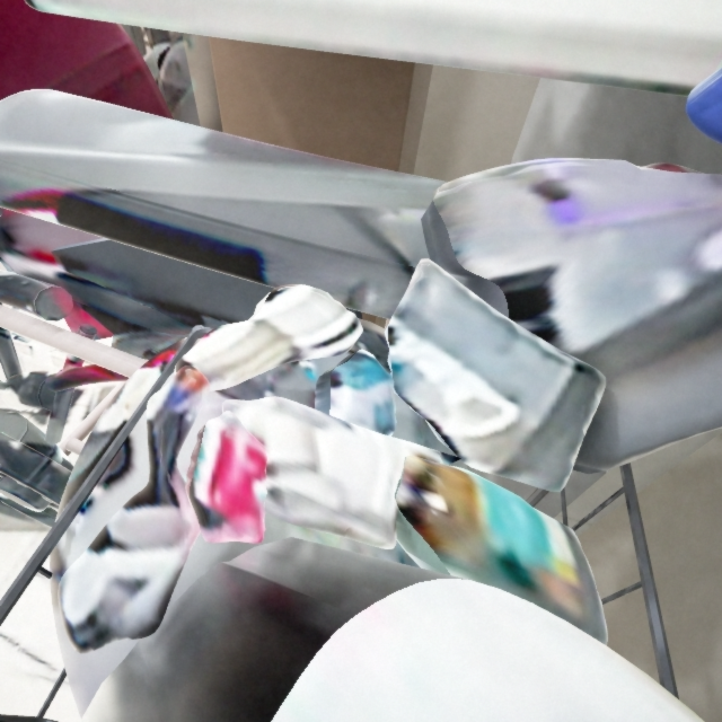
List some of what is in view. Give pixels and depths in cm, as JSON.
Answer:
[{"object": "grey sachet", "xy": [540, 410], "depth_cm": 15.5}, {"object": "white package", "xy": [308, 461], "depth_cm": 13.7}]

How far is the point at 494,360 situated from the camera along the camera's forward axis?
165 mm

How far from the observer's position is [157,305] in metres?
0.452

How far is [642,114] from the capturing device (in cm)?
47.6

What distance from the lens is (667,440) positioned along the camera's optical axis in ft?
0.499

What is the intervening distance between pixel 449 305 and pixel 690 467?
9.60 inches

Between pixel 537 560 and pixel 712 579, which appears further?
pixel 712 579

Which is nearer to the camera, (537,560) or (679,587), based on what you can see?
(537,560)

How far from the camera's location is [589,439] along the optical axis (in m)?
0.169

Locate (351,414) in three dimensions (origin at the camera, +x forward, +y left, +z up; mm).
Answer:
(166, 4, -20)

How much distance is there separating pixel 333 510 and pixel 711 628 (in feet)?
0.860

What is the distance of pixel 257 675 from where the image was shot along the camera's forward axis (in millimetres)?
77

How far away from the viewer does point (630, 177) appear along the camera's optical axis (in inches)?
6.08

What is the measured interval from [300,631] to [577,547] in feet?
0.271

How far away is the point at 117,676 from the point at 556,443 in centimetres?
14.6

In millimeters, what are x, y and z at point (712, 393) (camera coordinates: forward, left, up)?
(141, -113, -10)

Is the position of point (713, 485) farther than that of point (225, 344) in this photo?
Yes

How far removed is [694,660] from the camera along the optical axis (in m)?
0.256
